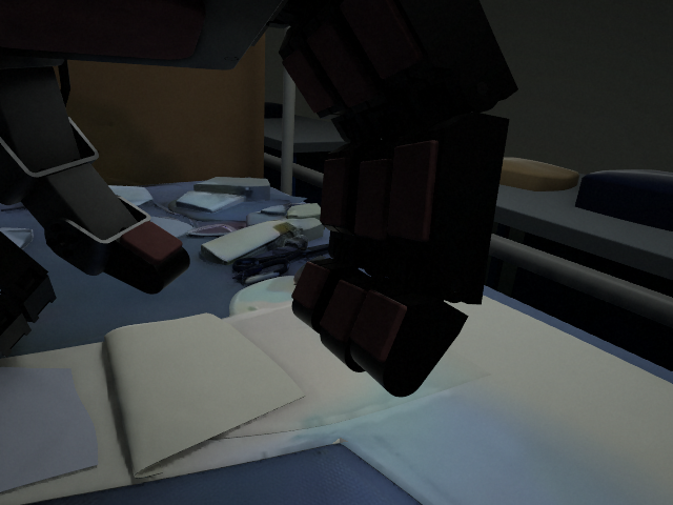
Q: How far from the camera would you say the point at column 587, row 296 is?
A: Approx. 1.245 metres
Q: Does the point at column 641, row 260 lie farther from the camera than the long cream block located at column 250, row 246? True or false?
A: True
Q: Estimate the camera's range to the black scissors located at column 283, row 259.
A: Approx. 0.687 metres
Q: In this picture, how far from the camera is the point at column 379, row 195?
A: Approx. 0.169 metres
Q: Looking at this photo, is the point at column 82, row 81 or the point at column 619, row 497 farther from where the picture was taken?
A: The point at column 82, row 81
Q: Please give distance of the point at column 379, row 195 from the black scissors located at column 283, row 259.
A: Approx. 0.527 metres
Q: Guess how far the point at column 672, row 379 is from the lens.
A: Approx. 0.478 metres
Q: Not the pixel distance, the real one: how far is the long cream block located at column 250, row 246 from the point at column 82, row 81?
A: Approx. 0.562 metres
